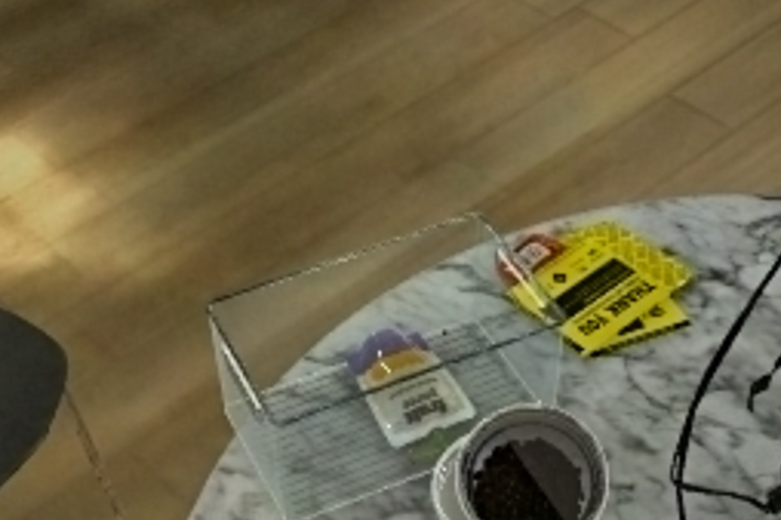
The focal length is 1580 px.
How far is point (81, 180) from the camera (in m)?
2.757
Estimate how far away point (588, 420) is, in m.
1.330
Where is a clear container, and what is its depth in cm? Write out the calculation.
Location: (398, 287)
Edge pixels: (230, 418), (561, 308)
Size in the image = sqrt((561 - 230)^2 + (418 - 308)^2) = 349 px
Real size ≈ 28.3 cm
Depth = focal length * real size / size in the image = 1580 * 28.3 / 349 = 128.1 cm
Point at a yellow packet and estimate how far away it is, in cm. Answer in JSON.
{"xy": [638, 272], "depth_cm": 144.9}
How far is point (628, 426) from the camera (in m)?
1.324
